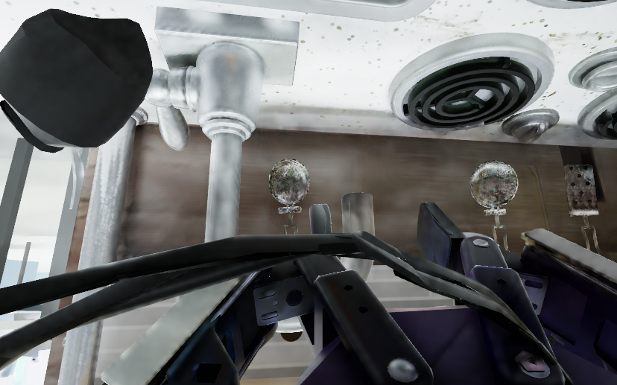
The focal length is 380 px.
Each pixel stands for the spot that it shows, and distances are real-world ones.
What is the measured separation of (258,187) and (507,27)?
0.829 feet

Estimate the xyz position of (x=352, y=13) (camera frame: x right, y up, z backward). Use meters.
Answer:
(0.029, 0.116, -0.242)

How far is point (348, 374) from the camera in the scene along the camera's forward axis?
3.10 inches

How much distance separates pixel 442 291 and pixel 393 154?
357 mm

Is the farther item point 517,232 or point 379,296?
point 517,232

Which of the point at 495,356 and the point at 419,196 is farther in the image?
the point at 419,196

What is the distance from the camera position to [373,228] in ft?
0.734

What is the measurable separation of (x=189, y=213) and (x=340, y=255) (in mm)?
319

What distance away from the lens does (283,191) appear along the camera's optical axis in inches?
13.16

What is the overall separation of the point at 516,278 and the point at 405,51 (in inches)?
8.88

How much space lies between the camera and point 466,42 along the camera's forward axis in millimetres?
264

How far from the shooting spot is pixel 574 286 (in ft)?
0.348

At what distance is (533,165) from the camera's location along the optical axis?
1.412 ft

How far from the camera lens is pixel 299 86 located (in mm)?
327

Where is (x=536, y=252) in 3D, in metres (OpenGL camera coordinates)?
(0.073, -0.019, -0.116)

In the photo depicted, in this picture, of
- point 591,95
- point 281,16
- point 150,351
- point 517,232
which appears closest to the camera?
point 150,351

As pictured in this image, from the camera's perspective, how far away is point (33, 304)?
0.056 metres

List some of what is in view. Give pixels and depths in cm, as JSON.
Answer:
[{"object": "perforated metal plate", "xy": [572, 176], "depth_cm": 35.9}, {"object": "round utensil", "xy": [288, 183], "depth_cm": 33.5}, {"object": "tap spout", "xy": [223, 185], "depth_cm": 23.1}, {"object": "hob knob", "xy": [600, 83], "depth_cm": 28.9}, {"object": "tap lever", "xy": [165, 84], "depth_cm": 24.7}]
